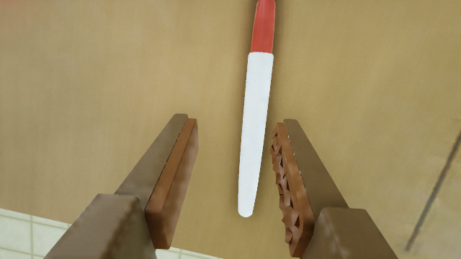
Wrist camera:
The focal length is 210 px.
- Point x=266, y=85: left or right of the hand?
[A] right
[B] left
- [A]
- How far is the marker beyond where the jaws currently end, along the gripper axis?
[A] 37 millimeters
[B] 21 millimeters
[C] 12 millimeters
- [A]
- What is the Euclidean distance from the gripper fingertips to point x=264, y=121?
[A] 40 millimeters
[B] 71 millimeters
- [A]
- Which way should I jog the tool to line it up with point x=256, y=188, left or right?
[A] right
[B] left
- [A]
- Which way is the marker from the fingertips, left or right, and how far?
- Right 9 millimeters.
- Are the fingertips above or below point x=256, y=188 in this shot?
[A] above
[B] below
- [A]
